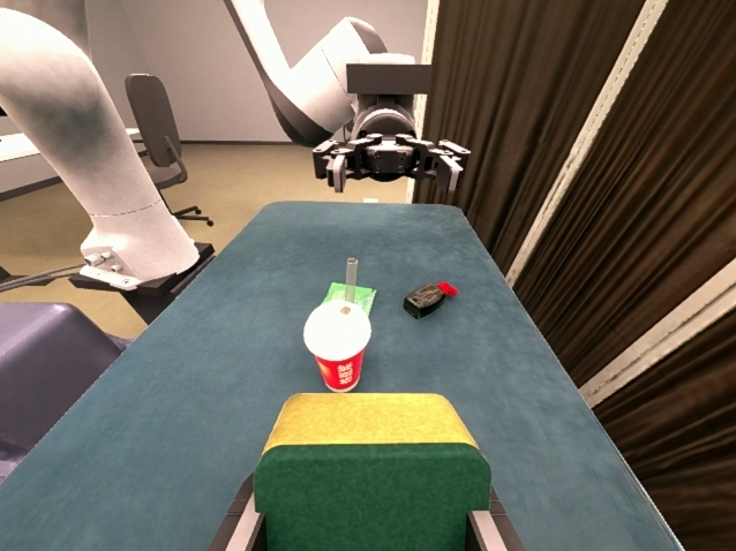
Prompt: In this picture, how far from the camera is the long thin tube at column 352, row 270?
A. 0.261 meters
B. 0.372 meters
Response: A. 0.261 meters

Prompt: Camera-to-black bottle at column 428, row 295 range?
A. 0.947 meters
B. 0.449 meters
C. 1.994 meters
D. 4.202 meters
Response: B. 0.449 meters

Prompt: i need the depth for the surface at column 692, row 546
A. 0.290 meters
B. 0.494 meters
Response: B. 0.494 meters

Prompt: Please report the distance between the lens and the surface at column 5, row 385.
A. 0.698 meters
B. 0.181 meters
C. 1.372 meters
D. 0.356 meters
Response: D. 0.356 meters

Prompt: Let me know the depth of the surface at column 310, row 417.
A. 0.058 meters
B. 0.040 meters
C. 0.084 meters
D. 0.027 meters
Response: C. 0.084 meters

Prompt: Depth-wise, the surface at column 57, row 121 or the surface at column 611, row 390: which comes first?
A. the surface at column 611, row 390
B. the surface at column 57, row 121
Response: B. the surface at column 57, row 121

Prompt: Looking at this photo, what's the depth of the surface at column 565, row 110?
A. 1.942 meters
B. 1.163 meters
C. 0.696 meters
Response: C. 0.696 meters

